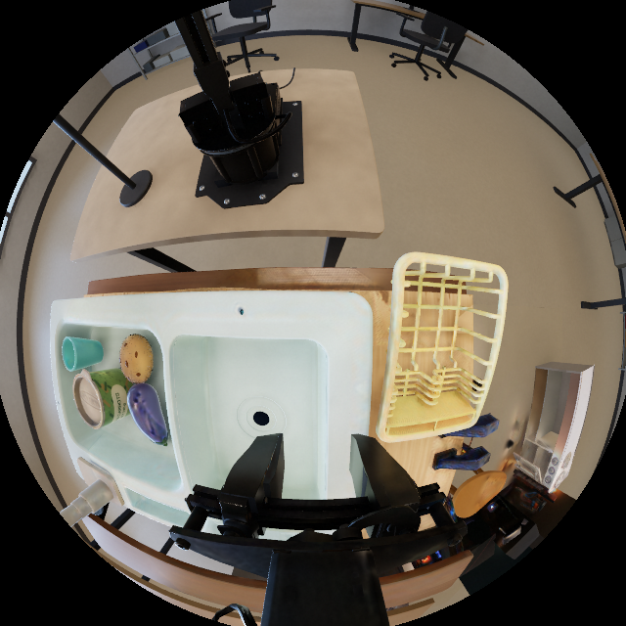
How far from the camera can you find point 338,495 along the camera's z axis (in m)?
0.138

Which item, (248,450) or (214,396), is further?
(214,396)

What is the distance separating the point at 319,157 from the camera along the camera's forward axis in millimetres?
268

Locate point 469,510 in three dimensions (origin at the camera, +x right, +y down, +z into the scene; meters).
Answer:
(0.642, 0.806, 0.485)

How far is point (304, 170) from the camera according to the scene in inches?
10.45

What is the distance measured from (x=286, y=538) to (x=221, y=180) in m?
0.416

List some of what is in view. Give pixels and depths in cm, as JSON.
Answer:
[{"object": "yellow dish rack", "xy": [392, 419], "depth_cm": 19.0}, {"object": "blue clamp", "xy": [477, 461], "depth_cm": 18.0}, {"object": "brown spotted toy", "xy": [137, 358], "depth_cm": 17.4}, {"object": "stool", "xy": [480, 492], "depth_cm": 49.2}, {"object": "teal cup", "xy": [92, 352], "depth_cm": 17.6}, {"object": "purple eggplant", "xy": [146, 398], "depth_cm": 16.8}]

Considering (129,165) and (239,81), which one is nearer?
(239,81)

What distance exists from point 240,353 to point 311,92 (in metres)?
0.480

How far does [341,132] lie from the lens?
10.74 inches

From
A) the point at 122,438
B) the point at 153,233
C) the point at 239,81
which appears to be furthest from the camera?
the point at 153,233

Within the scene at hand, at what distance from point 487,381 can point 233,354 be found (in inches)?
10.37

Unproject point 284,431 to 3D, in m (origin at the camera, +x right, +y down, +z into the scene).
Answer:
(-0.028, 0.115, 0.194)

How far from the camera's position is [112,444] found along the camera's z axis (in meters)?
0.169

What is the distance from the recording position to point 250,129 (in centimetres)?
17.1

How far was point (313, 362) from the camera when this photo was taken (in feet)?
0.652

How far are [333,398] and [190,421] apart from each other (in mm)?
130

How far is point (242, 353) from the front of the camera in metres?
0.199
